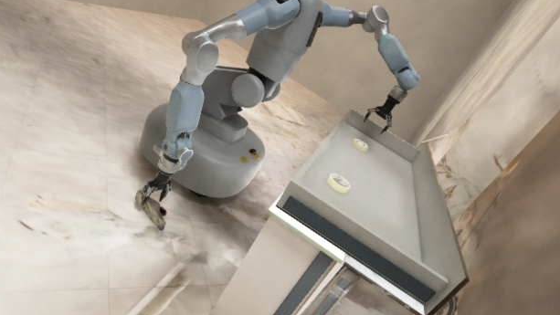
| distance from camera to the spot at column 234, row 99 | 1.49 metres. |
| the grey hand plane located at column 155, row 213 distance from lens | 1.34 metres. |
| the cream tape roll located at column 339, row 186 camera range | 1.21 metres. |
